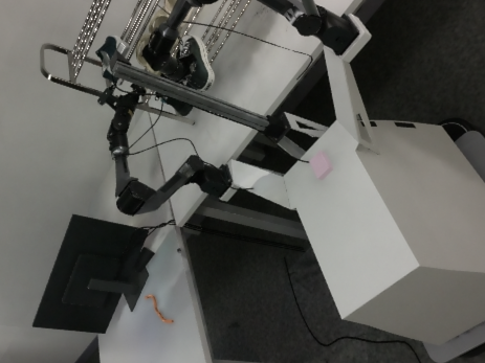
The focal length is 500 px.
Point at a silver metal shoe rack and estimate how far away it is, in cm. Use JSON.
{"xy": [72, 62], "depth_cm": 183.1}
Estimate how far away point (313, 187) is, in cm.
145.3
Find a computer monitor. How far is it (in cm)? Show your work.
Pixel: (92, 254)
Opposite edges: (53, 265), (139, 296)
Apparent size = sqrt((139 - 53)^2 + (296 - 265)^2) = 91 px
True size: about 38.8 cm
Distance from the camera = focal length * true size / apparent size = 500 * 38.8 / 91 = 213.2 cm
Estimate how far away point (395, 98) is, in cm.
209.2
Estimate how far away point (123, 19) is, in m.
2.114
